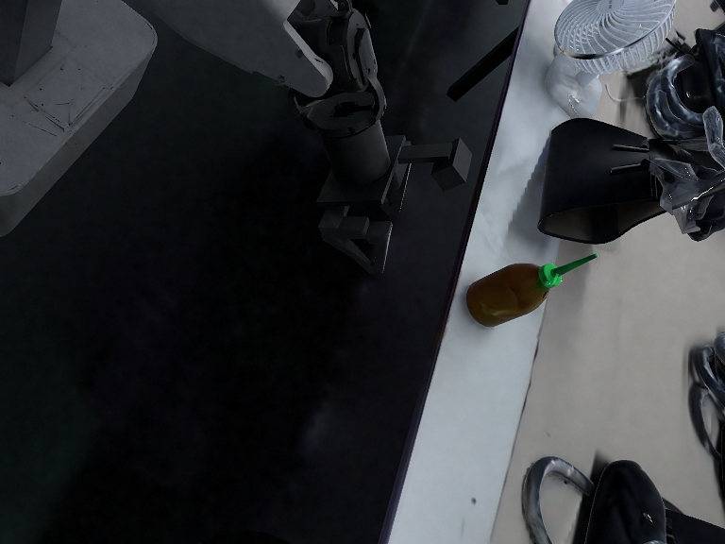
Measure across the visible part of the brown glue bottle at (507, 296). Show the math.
Real span ≈ 6.1 cm
Opposite edges: (496, 271), (517, 318)
Apparent span = √((517 − 496)² + (318 − 271)²) = 51 px
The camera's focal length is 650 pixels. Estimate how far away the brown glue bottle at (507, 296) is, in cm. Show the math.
Distance from the camera = focal length × real span ÷ apparent span = 650 × 6.1 ÷ 51 = 77.7 cm
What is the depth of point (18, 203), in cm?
111.0
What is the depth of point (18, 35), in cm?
100.6
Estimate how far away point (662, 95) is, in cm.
110.0
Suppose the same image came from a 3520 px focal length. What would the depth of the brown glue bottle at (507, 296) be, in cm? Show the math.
Distance from the camera = focal length × real span ÷ apparent span = 3520 × 6.1 ÷ 51 = 421.0 cm
